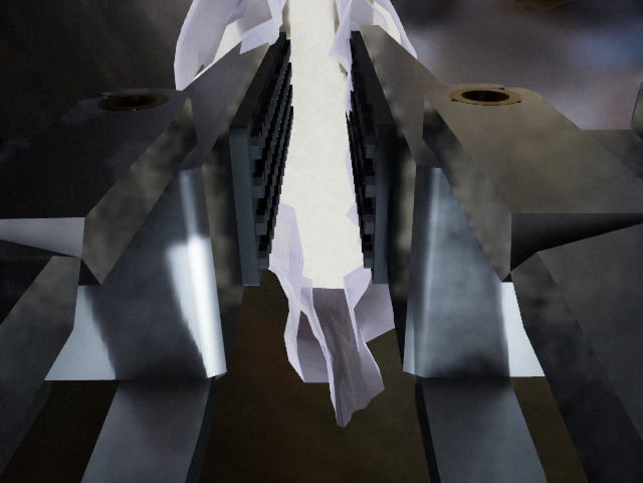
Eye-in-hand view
viewer distance to the spot at 446,466 (inches)	1.9
measured distance the spot at 446,466 to the spot at 88,413 (inches)	4.5
the spot at 302,447 observed depth (inches)	6.8
line length the spot at 145,277 to the spot at 489,16 (inches)	12.4
point-to-point distance the spot at 302,447–the spot at 249,344 (inches)	1.7
lens-to-spot at 489,16 distance (inches)	12.5
nearer item, the spot at 145,277 vs the spot at 88,413	spot at 145,277
the spot at 506,257 depth estimate (inches)	1.1
